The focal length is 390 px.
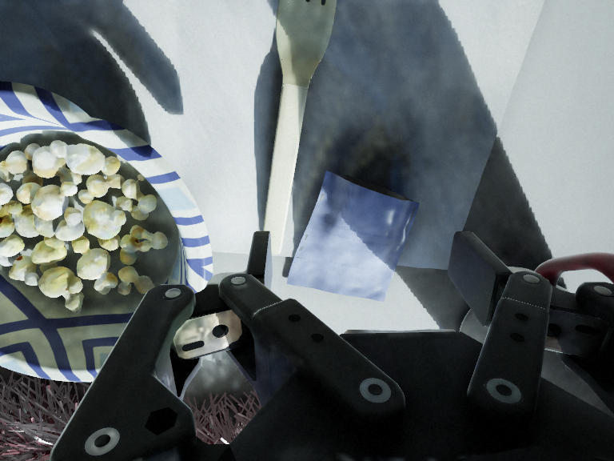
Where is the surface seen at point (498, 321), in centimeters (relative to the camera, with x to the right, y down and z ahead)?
(4.7, 2.2, 9.4)

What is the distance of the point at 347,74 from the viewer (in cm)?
17.9

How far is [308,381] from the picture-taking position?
0.279ft

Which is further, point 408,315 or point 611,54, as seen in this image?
point 408,315

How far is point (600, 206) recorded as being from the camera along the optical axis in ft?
0.687

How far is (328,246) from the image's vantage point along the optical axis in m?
0.201

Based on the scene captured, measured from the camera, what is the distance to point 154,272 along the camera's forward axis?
21.8 centimetres

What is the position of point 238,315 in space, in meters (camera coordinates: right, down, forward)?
(-0.019, 0.024, 0.107)

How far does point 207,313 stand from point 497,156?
16.4 cm

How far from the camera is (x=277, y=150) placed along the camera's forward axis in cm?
18.0

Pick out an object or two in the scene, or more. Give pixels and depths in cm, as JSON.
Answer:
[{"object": "blue small wrapper", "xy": [356, 212], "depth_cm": 18.0}, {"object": "cream fork", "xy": [305, 50], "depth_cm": 17.1}]

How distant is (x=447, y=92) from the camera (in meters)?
0.183

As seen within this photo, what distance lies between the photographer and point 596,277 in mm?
227

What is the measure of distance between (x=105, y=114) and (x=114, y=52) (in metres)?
0.029

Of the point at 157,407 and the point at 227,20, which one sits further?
the point at 227,20

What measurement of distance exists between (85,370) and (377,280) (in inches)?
6.34

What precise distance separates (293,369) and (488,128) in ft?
0.502

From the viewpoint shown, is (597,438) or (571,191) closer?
(597,438)
